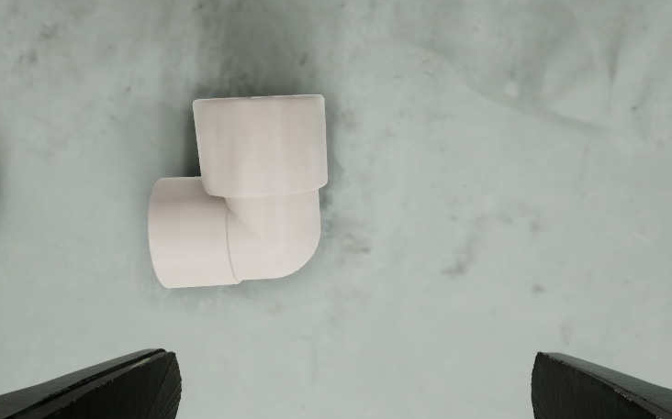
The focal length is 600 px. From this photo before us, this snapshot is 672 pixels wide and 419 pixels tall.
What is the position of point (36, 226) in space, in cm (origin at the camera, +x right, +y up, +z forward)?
(-9.7, -0.6, 20.0)

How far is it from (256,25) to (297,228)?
7.0 cm

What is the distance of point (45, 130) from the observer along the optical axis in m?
0.199

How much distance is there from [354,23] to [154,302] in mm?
111

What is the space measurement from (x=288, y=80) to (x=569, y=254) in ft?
0.351

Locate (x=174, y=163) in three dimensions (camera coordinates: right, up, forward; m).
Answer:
(-0.052, 0.015, 0.197)

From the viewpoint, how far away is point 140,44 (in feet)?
0.644

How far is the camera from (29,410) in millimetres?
78

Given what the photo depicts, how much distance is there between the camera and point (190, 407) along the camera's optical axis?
200 mm

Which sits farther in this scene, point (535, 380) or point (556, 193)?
point (556, 193)

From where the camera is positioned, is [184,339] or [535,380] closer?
[535,380]

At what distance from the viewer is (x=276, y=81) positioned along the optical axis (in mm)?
195

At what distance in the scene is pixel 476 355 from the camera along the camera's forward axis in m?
0.195

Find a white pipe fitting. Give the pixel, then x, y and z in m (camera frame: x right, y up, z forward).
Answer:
(274, 167), at (-0.016, 0.011, 0.159)

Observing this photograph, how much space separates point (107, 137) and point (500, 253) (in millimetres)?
132

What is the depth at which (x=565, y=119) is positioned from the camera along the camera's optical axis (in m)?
0.190

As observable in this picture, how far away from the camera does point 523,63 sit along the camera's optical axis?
190 millimetres
